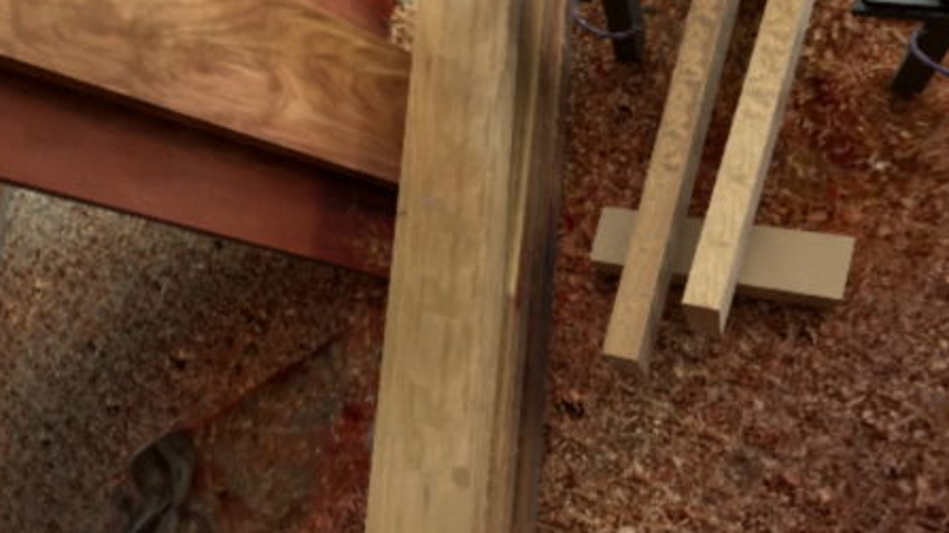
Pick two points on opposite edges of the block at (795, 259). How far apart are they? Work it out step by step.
Physical span ≈ 10.7 cm
Edges: (788, 303), (800, 231)
Span in the image = √((800 - 788)² + (303 - 231)²) = 73 px
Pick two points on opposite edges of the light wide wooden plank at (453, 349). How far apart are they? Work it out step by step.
Physical span ≈ 16.3 cm
Edges: (384, 344), (494, 352)
Span in the image = √((494 - 384)² + (352 - 344)²) = 110 px
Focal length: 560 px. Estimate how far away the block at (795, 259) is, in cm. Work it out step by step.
Depth = focal length × physical span / span in the image = 560 × 10.7 / 73 = 82.1 cm
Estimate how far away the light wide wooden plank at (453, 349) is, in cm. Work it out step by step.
Depth = focal length × physical span / span in the image = 560 × 16.3 / 110 = 83.0 cm
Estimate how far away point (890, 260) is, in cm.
79.3
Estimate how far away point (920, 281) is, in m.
0.762
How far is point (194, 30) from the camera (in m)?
0.811
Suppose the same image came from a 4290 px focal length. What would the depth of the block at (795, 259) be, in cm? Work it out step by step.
Depth = focal length × physical span / span in the image = 4290 × 10.7 / 73 = 628.8 cm
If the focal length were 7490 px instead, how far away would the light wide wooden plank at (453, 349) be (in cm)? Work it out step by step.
Depth = focal length × physical span / span in the image = 7490 × 16.3 / 110 = 1109.9 cm
